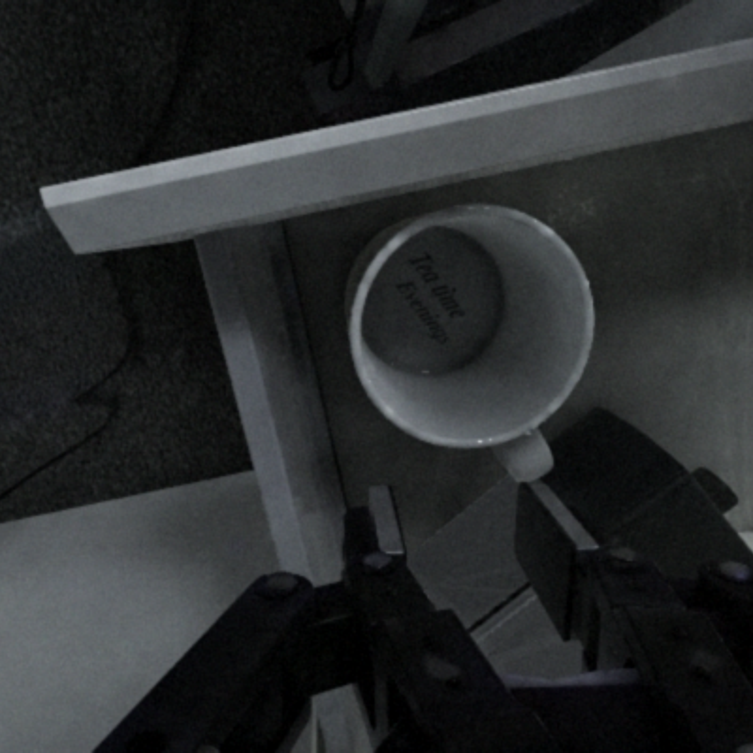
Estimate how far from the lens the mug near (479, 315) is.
Close to 31.9 cm.
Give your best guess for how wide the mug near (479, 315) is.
I'd say 9.5 cm.
